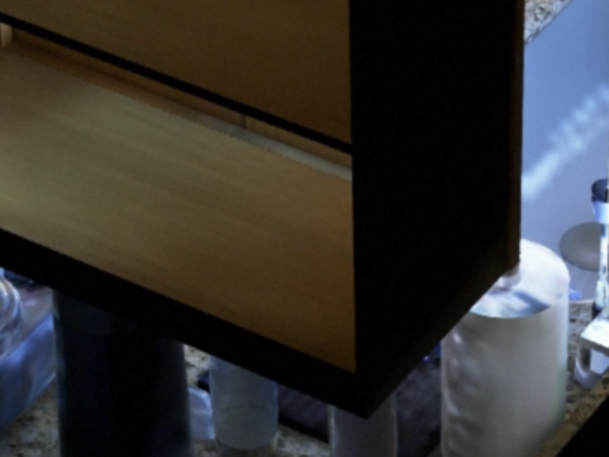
Estimate, in the real 3D scene, the distance from the point at column 338, row 438 to the point at column 553, row 270. I need it in centimetres.
Answer:
about 33 centimeters
Taking depth into account, what's the distance between the point at column 22, row 121 and the point at column 204, row 186, in centimetres?
Answer:
about 25 centimeters
What's the as-the-crow-flies distance from the point at column 332, row 446 to the point at column 36, row 417, in centimetres?
Answer:
about 47 centimeters
The point at column 332, row 446 — depth, in centimetres?
Answer:
about 420 centimeters
